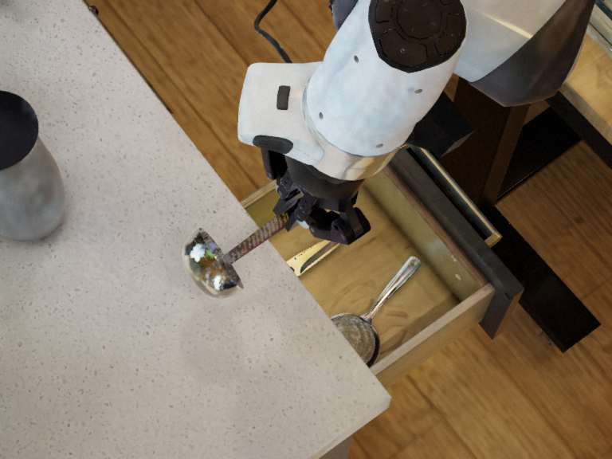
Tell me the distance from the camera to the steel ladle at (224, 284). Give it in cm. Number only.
110.8
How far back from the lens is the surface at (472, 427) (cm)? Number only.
210.4
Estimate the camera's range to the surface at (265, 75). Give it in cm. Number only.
97.4
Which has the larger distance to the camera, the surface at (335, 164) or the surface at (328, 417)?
surface at (328, 417)
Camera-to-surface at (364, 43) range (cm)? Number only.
84.7
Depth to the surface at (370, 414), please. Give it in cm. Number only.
117.9
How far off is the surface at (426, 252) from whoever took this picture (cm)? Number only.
155.1
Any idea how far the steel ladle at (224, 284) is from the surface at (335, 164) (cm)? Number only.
19.7
